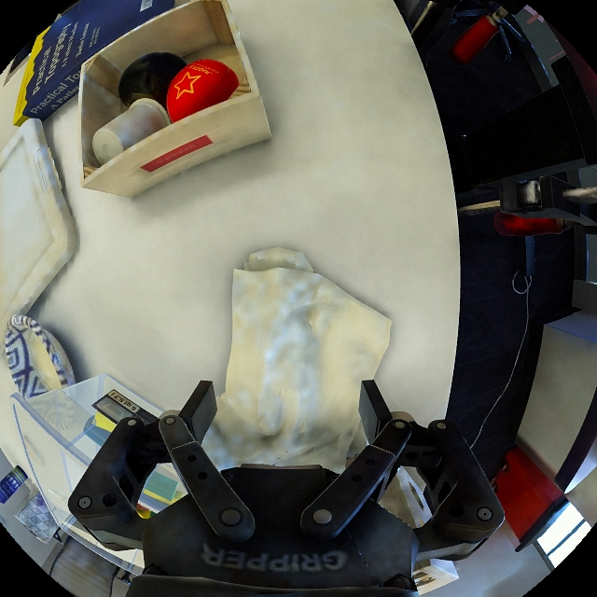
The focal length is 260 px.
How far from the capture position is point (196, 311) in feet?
0.649

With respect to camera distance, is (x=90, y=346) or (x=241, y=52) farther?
(x=90, y=346)

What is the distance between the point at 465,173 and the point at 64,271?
20.29 inches

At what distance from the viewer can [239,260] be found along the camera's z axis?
19.0 centimetres

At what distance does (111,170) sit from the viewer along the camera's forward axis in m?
0.120

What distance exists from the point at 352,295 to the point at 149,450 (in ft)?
0.551

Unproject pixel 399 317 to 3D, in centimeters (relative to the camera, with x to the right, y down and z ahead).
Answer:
(8.3, 1.6, 19.9)

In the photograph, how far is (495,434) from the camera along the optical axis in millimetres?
1138

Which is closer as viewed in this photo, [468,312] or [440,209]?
[440,209]

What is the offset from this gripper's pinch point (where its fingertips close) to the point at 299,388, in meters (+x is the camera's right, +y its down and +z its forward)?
(0.008, 0.009, 0.025)

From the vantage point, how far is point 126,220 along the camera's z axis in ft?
0.597

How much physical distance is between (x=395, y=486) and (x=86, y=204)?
1.253ft

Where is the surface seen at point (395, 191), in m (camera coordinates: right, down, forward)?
(0.075, -0.083, 0.179)

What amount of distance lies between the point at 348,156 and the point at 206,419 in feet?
0.663

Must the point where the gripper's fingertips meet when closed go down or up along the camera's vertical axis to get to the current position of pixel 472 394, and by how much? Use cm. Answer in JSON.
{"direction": "down", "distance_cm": 44.3}

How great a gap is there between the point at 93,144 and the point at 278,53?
169 mm

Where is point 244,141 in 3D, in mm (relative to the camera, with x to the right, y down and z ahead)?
(-40, -116, 163)

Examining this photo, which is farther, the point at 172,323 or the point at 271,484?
the point at 172,323

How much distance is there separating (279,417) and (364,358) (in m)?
0.080

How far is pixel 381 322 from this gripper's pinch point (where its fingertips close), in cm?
8.8

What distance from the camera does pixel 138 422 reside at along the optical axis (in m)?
0.090

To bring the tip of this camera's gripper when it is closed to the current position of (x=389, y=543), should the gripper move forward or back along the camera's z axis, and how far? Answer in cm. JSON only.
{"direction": "back", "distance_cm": 10.9}

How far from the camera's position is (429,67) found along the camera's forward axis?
0.743m

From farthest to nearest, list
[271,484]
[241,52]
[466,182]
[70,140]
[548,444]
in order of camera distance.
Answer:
1. [548,444]
2. [466,182]
3. [70,140]
4. [241,52]
5. [271,484]

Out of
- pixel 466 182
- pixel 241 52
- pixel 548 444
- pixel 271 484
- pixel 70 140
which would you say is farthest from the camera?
pixel 548 444

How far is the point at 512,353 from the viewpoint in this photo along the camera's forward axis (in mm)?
1021

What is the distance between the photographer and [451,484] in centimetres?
6.3
